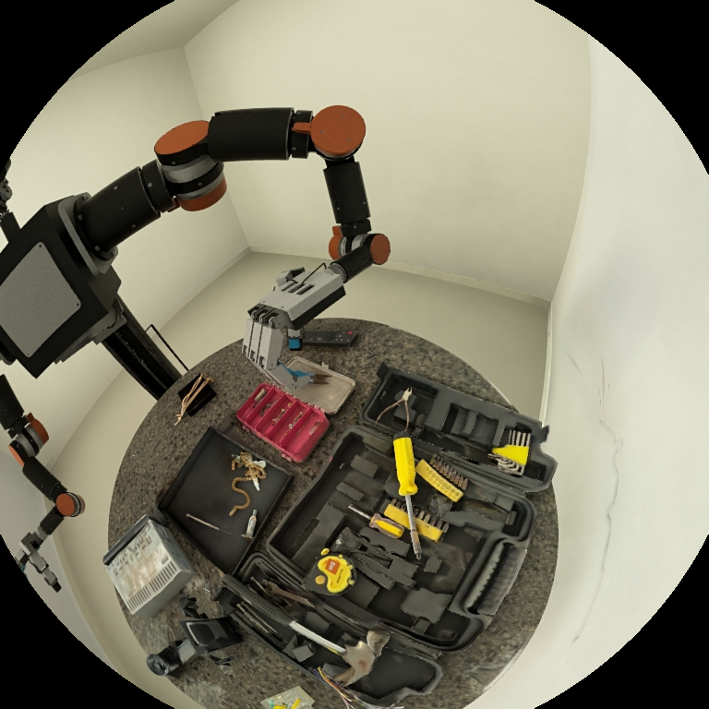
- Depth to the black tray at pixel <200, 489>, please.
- As far as I can tell, the black tray at pixel <200, 489> is 439mm from the camera.
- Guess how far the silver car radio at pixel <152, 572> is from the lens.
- The photo places the silver car radio at pixel <152, 572> at a depth of 279mm.
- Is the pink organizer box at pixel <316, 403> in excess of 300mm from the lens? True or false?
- true
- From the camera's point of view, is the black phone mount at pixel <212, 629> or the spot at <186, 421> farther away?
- From the camera's viewpoint, the farther of the spot at <186, 421> and the black phone mount at pixel <212, 629> is the spot at <186, 421>.
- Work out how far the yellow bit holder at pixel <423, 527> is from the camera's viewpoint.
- The distance between the lens and the yellow bit holder at pixel <423, 527> is 328mm.
